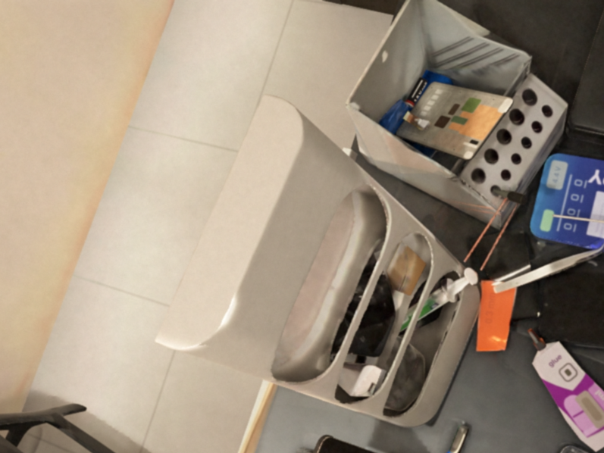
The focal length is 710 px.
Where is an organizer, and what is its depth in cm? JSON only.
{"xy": [284, 302], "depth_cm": 48.0}
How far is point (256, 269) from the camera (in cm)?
44.7
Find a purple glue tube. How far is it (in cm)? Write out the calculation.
Position in the image: (575, 406)
Edges: (559, 408), (594, 382)
Span in the image = √((594 - 559)² + (408 - 382)²) = 44 px
Real span ≈ 4.2 cm
Distance from the camera = focal length × real span / span in the image = 710 × 4.2 / 44 = 67.8 cm
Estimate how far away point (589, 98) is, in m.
0.720
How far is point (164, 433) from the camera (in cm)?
163.4
